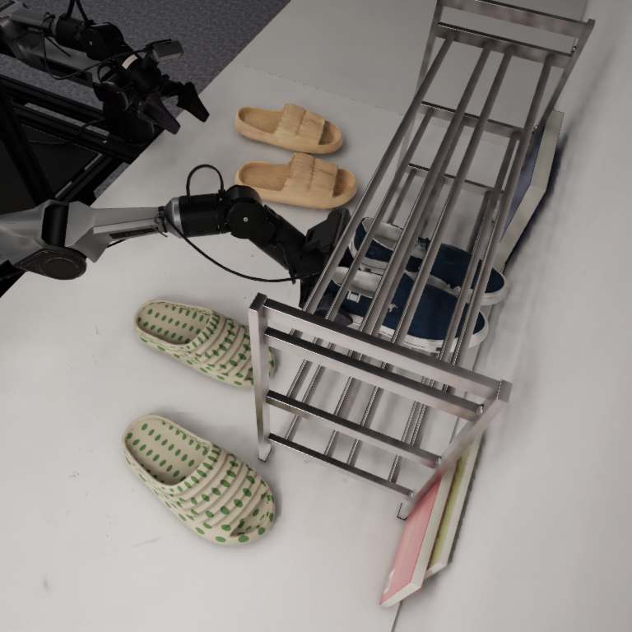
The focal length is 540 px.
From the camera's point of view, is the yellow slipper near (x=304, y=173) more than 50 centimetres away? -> yes
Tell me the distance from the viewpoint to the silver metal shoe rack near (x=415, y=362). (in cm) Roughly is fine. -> 45 centimetres
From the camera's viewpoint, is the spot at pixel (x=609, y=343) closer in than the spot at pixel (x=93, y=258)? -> yes
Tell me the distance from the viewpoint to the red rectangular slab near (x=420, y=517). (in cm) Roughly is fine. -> 64 centimetres
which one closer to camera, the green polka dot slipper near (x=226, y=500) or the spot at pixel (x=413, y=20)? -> the green polka dot slipper near (x=226, y=500)
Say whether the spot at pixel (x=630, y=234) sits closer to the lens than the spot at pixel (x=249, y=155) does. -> yes
